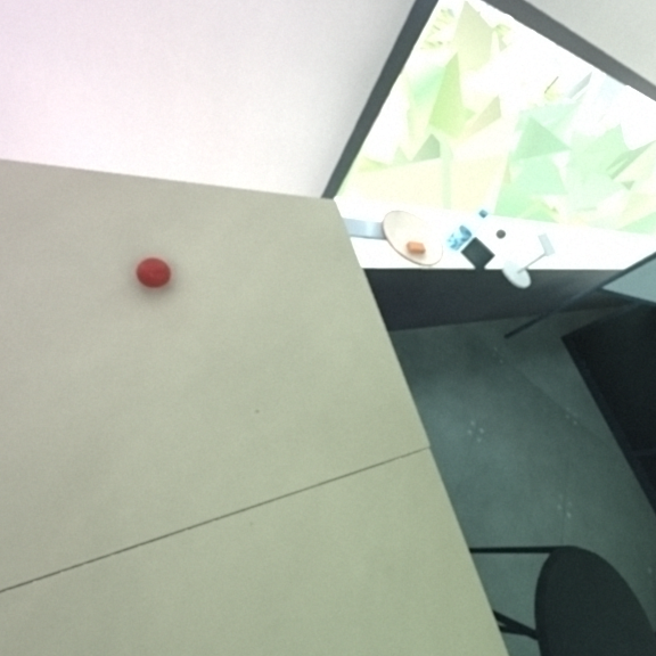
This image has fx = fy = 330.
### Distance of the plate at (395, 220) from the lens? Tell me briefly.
Depth: 1.068 meters.

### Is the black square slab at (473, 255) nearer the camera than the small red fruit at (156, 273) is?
no

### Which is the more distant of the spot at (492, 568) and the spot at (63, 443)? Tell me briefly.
The spot at (492, 568) sits farther back.

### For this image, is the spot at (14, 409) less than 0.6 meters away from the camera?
yes

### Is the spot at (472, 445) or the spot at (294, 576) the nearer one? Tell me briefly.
The spot at (294, 576) is nearer.

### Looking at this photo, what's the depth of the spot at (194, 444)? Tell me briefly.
Roughly 0.303 meters.

